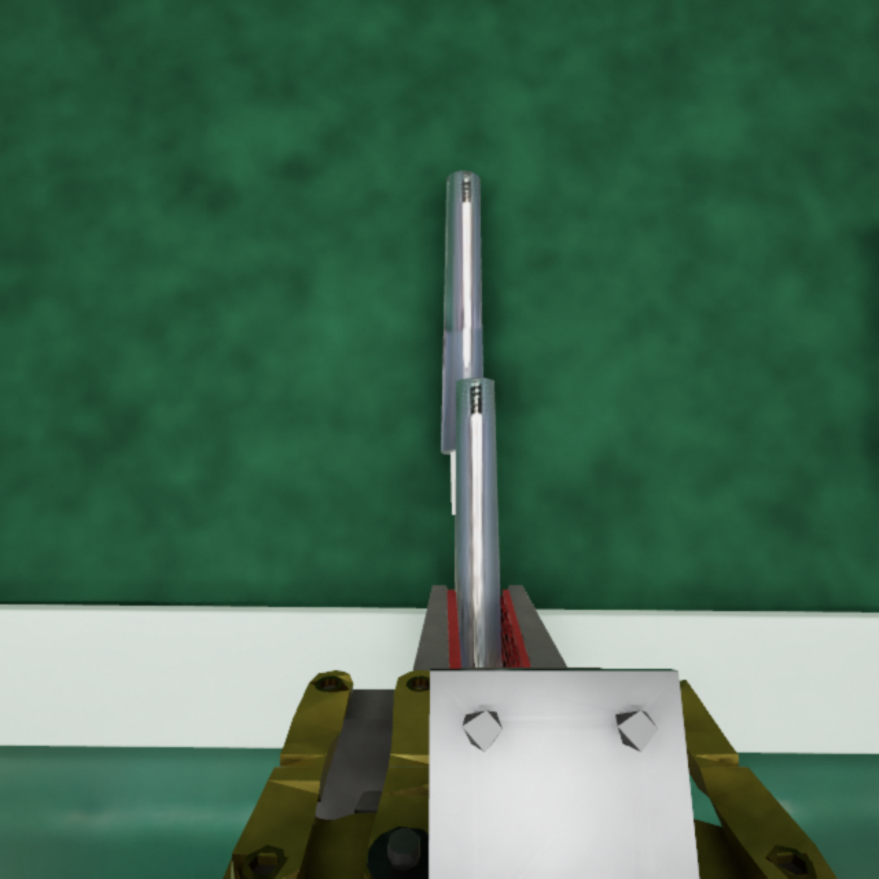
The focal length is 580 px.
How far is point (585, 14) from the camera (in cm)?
25.2
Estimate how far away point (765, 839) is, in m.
0.09
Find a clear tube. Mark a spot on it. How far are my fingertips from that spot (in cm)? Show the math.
Where the fingertips would meet: pixel (477, 623), depth ≈ 18.9 cm
Clear tube: pixel (478, 499), depth ≈ 18.8 cm
Forward = object depth - fingertip depth = 18.8 - 18.9 = -0.1 cm
Right of the fingertips ≈ 0.0 cm
Down from the fingertips ≈ -4.0 cm
Total distance = √(forward² + right² + down²) = √((-0.1)² + 0.0² + (-4.0)²) = 4.0 cm
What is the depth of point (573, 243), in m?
0.24
